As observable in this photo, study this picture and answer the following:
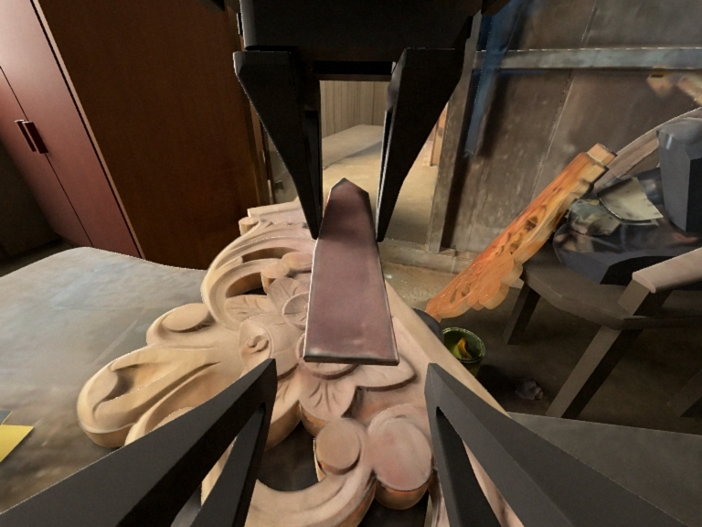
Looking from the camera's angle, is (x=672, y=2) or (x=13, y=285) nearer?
(x=13, y=285)

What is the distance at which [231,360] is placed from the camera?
21.1 cm

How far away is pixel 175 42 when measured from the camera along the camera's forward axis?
863 mm

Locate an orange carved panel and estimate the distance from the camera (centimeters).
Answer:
(475, 290), 68.8 centimeters

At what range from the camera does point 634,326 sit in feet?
1.596

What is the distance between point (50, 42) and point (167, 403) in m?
0.968

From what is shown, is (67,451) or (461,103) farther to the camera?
(461,103)

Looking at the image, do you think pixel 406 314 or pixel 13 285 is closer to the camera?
pixel 406 314

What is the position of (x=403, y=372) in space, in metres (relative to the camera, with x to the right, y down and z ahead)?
(0.036, 0.075, 0.201)

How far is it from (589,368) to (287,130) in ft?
2.338

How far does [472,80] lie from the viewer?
906 millimetres

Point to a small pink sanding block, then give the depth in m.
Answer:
(343, 252), 0.140 m

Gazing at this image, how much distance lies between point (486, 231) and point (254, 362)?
43.04 inches

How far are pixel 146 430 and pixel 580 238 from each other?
0.712 meters

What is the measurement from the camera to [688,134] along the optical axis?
1.488 ft

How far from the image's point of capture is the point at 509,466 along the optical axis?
0.180 feet

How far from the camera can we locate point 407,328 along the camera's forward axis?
0.236m

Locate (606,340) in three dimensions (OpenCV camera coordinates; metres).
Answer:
(0.462, 0.140, 0.529)

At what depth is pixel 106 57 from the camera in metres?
0.737
